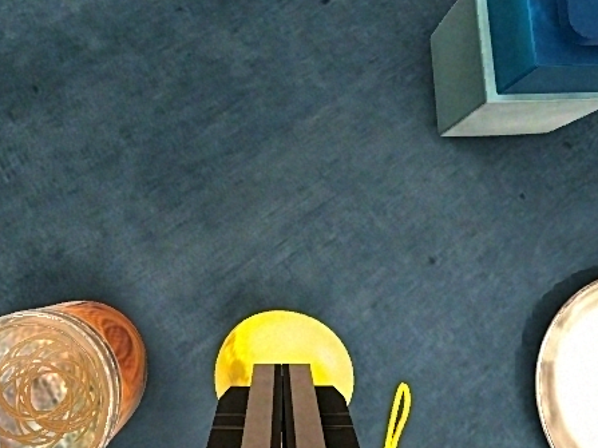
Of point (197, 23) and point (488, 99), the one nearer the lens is point (488, 99).
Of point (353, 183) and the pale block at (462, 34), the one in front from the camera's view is the pale block at (462, 34).
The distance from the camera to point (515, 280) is 28.4 cm.
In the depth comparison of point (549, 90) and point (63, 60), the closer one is point (549, 90).
